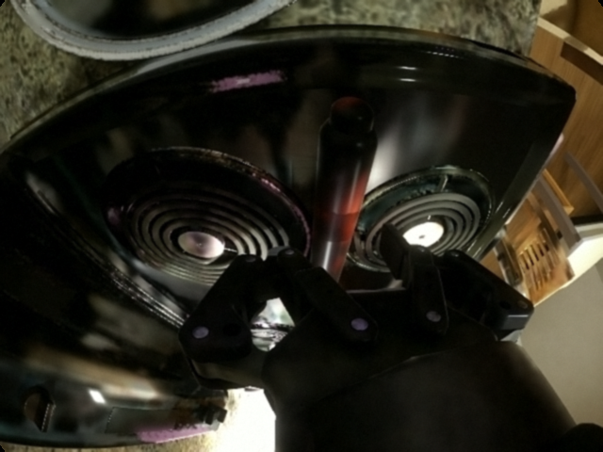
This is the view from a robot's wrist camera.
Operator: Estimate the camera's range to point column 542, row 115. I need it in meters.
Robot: About 0.130 meters.
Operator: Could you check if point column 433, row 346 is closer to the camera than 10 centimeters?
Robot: Yes.
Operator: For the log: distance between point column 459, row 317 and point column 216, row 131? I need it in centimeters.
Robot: About 17.0 centimeters.
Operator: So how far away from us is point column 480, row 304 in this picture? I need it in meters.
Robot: About 0.105 meters.
